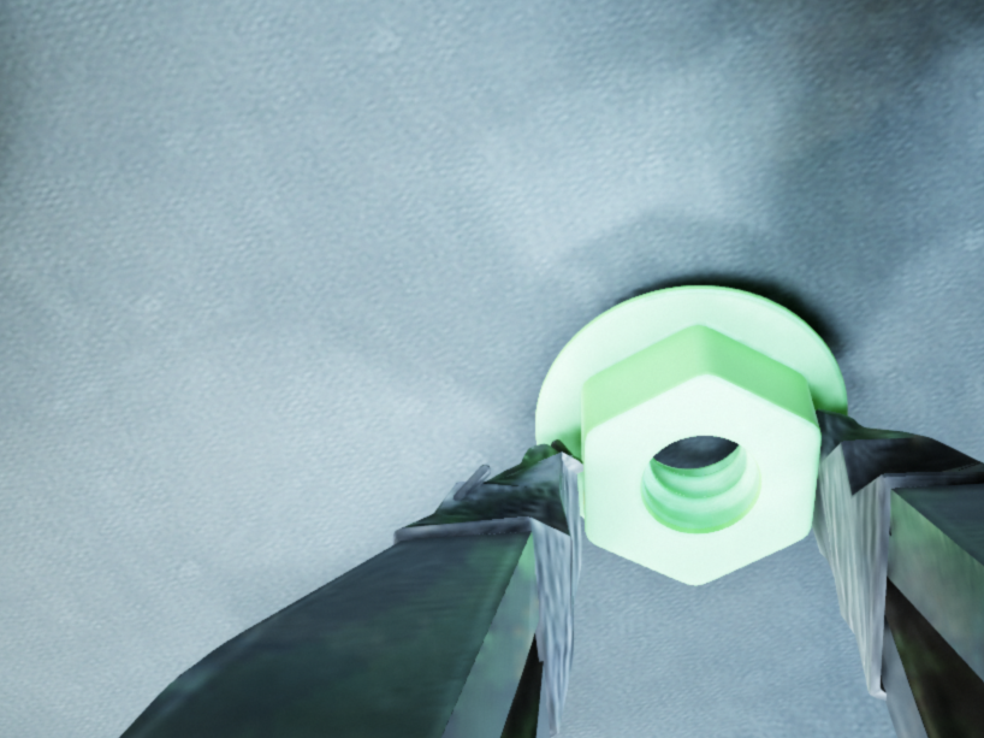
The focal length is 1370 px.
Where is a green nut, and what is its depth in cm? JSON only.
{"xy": [728, 518], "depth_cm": 14.7}
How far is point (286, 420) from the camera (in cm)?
16.1
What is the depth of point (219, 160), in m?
0.141
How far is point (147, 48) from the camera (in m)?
0.133
